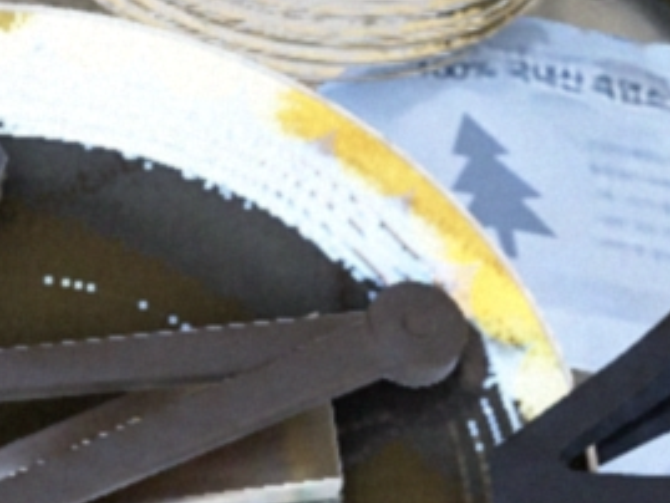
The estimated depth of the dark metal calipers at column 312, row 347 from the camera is 12.0 inches.
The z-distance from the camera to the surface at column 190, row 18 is 21.5 inches.
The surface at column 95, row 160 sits 13.4 inches from the camera.
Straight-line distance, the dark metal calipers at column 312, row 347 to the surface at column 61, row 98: 3.1 inches.
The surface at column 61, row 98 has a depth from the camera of 13.4 inches.
